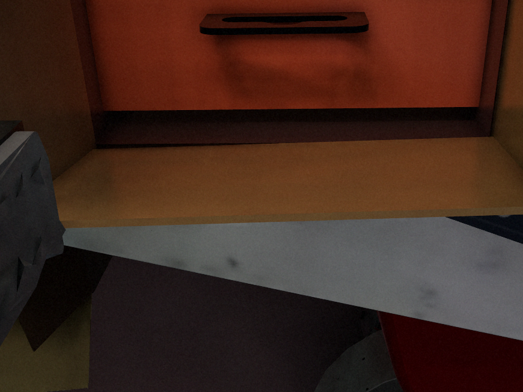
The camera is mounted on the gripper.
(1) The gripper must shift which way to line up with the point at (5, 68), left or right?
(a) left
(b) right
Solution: a
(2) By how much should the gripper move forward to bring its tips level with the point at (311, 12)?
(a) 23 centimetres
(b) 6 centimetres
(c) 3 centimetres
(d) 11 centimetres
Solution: d
